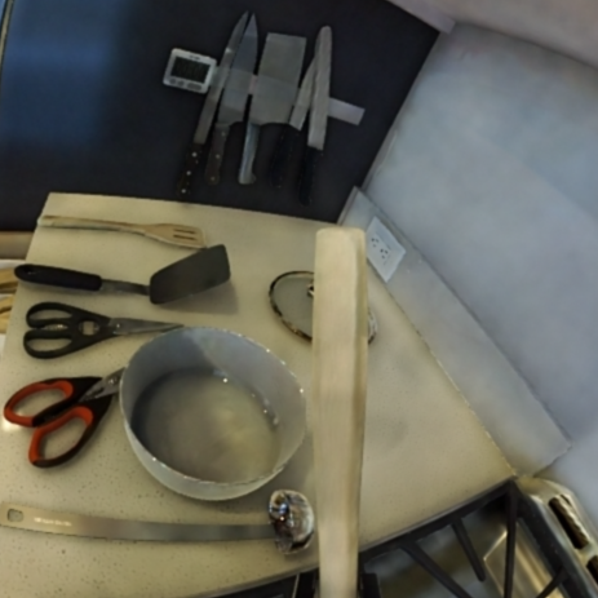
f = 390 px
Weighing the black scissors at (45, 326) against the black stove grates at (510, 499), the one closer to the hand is the black stove grates.
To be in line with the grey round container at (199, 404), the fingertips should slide 14.8 centimetres left.
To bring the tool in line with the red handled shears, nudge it left.
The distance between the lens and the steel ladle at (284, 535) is 32.2 centimetres.
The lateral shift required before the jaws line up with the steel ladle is 5.0 centimetres left.
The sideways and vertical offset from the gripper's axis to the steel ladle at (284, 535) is 5.0 centimetres left and 6.9 centimetres down.
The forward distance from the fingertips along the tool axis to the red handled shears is 16.7 centimetres.
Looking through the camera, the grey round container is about 38.9 centimetres away.
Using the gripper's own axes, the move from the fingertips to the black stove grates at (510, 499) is 20.6 centimetres right, 7.5 centimetres down and 28.4 centimetres forward.
